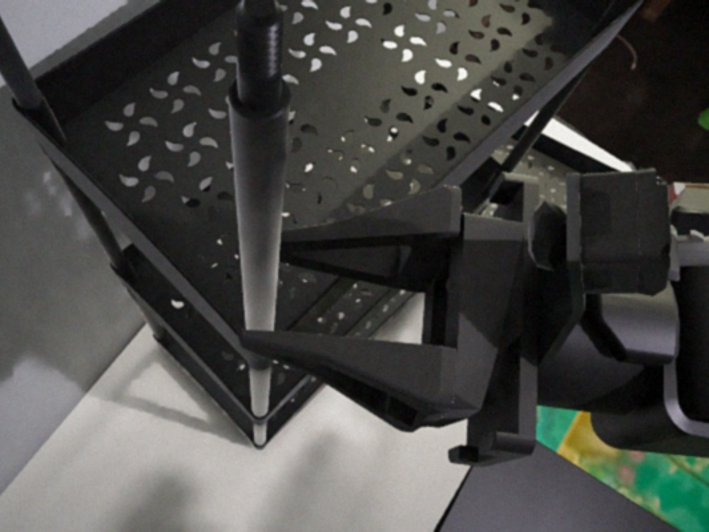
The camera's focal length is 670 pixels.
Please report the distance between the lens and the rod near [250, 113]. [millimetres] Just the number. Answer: 132
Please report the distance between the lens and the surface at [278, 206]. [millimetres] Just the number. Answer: 175
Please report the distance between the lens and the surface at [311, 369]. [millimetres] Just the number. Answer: 255
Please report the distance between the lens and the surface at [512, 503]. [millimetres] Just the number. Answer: 1267
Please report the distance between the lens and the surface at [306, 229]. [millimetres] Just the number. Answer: 251
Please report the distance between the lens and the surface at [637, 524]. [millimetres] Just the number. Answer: 1285
